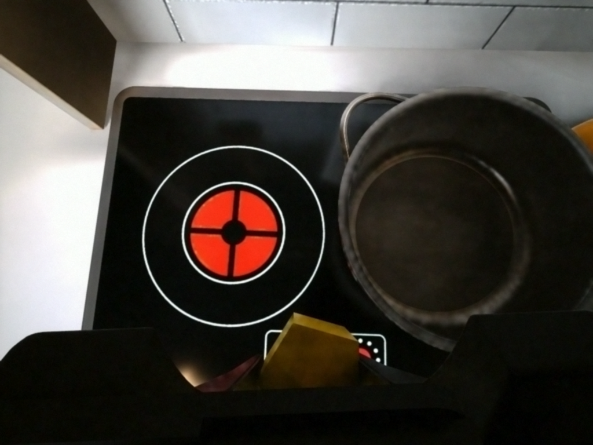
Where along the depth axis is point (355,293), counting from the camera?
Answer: Around 203 mm.
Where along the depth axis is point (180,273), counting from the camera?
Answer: Around 207 mm.
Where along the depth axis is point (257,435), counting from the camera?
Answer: Around 38 mm.
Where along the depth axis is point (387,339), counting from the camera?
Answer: Around 198 mm.
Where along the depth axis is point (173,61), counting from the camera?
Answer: Around 236 mm.
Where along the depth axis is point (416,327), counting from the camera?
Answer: Around 150 mm.
